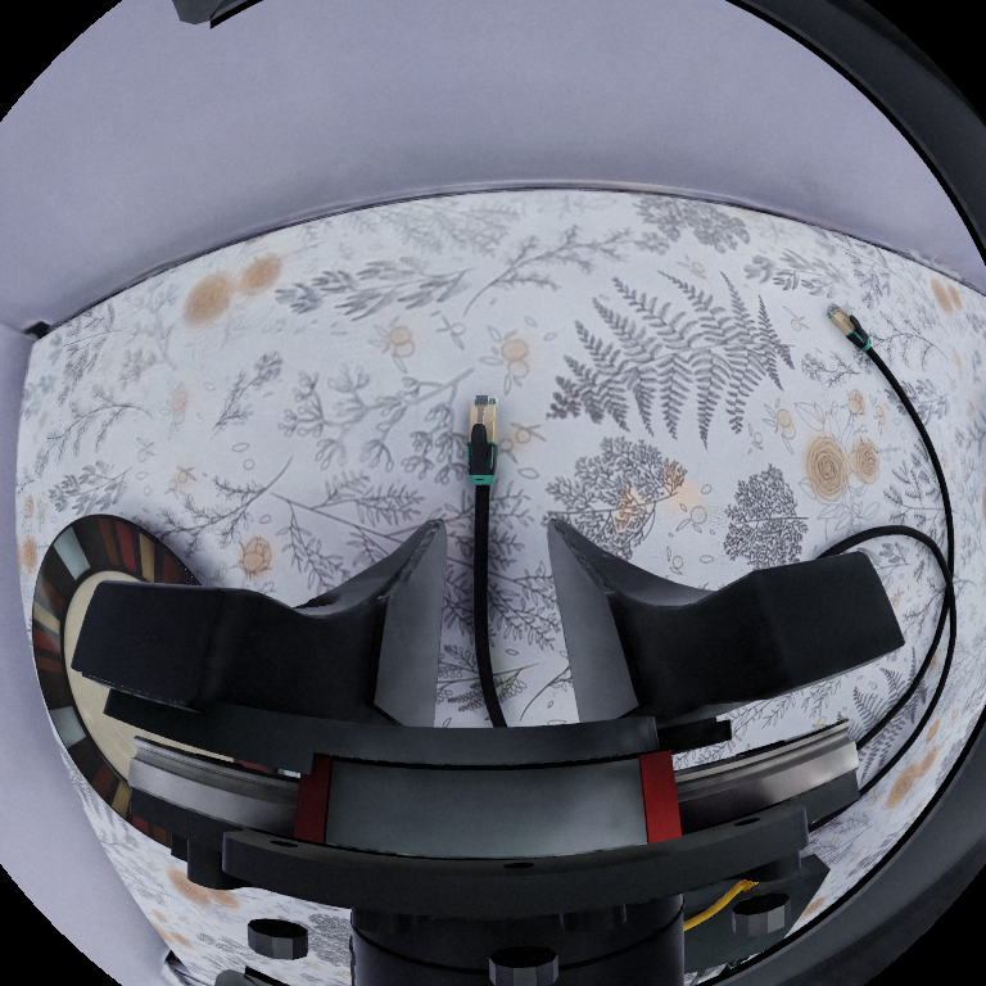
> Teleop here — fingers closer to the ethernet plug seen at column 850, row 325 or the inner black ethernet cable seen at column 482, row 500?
Considering the ethernet plug seen at column 850, row 325 and the inner black ethernet cable seen at column 482, row 500, the one nearest the gripper tips turns out to be the inner black ethernet cable.
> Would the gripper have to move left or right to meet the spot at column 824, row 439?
With the gripper as reference, the spot at column 824, row 439 sits to the right.
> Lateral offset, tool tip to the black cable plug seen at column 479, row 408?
With respect to the gripper tips, the lateral displacement of the black cable plug seen at column 479, row 408 is 0.005 meters to the left.
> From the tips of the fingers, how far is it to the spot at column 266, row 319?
Distance from the fingertips to the spot at column 266, row 319: 0.173 meters.
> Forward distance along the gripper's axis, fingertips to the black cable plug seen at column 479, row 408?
The black cable plug seen at column 479, row 408 lies ahead of the gripper tips, along the gripper axis, by 0.057 meters.
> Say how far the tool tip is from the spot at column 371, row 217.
The spot at column 371, row 217 lies roughly 0.191 meters from the fingertips.
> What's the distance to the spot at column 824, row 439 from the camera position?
In camera coordinates, the spot at column 824, row 439 has a depth of 0.197 meters.
